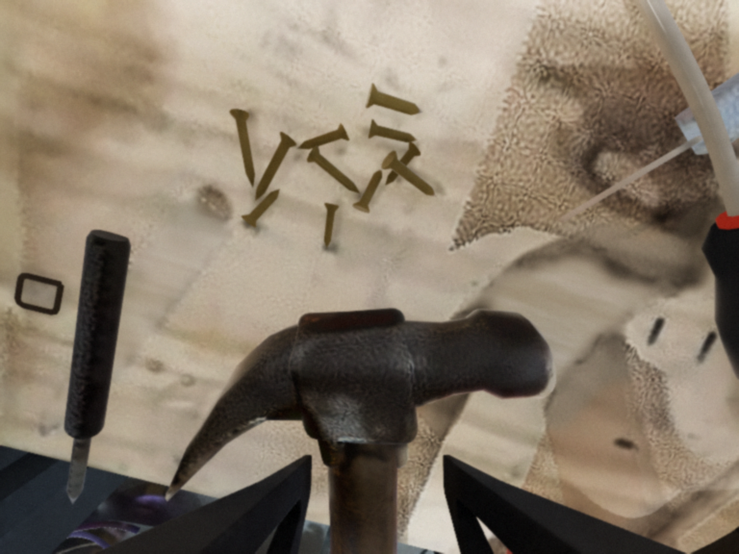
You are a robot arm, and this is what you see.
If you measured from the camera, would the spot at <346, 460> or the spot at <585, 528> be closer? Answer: The spot at <585, 528>
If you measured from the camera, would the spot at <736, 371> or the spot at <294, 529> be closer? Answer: The spot at <294, 529>
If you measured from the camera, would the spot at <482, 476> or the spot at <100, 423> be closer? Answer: The spot at <482, 476>
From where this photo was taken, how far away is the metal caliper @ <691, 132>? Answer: 0.083 m
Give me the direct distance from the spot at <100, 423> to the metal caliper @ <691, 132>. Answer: 0.247 m
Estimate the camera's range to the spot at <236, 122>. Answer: 0.079 m
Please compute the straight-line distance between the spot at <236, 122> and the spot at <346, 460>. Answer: 0.122 m
